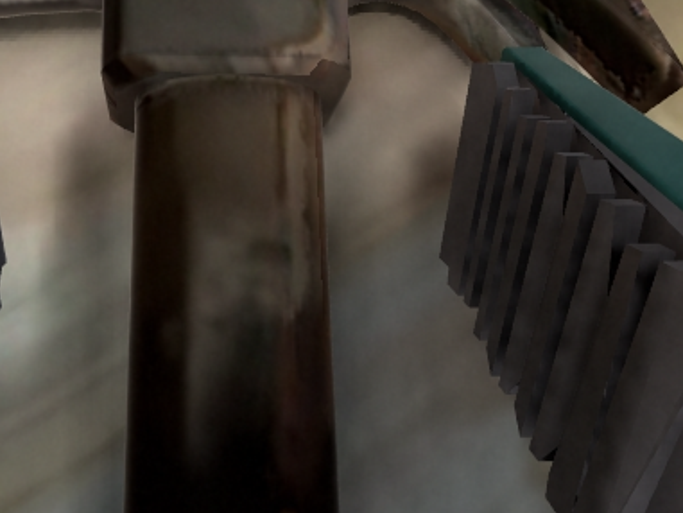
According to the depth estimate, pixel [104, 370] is 4.5 inches from the camera.
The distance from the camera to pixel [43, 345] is 4.4 inches.
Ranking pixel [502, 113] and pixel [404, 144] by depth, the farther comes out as pixel [404, 144].
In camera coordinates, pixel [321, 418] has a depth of 3.8 inches.
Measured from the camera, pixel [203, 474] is 3.5 inches away.
